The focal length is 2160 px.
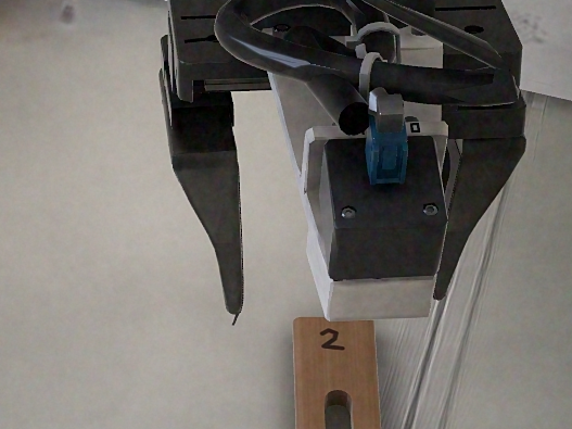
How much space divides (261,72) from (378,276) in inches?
3.21

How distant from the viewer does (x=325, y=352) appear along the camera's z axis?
0.723 metres

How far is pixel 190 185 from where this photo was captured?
0.642m

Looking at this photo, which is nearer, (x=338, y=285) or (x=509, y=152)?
(x=338, y=285)

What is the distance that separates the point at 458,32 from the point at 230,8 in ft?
0.278

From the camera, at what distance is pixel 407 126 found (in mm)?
575

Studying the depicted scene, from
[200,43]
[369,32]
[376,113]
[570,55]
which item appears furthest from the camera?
[570,55]

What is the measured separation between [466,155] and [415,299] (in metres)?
0.075

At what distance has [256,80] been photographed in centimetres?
63.1

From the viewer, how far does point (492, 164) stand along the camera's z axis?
25.52 inches

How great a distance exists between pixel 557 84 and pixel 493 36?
0.601ft

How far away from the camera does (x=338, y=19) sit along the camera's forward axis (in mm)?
621

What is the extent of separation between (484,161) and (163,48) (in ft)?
0.352

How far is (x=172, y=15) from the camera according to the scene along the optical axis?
64.8 cm

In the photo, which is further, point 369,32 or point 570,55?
point 570,55

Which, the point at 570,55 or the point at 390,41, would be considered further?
the point at 570,55

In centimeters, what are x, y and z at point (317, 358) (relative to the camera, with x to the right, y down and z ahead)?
(1.0, 4.8, 72.1)

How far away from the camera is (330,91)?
22.04 inches

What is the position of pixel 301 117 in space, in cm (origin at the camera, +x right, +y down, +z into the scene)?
(0.4, -2.7, 60.3)

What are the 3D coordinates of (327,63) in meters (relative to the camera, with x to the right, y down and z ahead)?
(0.011, -0.039, 0.568)

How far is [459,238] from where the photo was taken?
0.675m

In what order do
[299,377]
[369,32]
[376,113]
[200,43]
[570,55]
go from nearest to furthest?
1. [376,113]
2. [369,32]
3. [200,43]
4. [299,377]
5. [570,55]

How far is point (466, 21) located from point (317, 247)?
10.1 centimetres
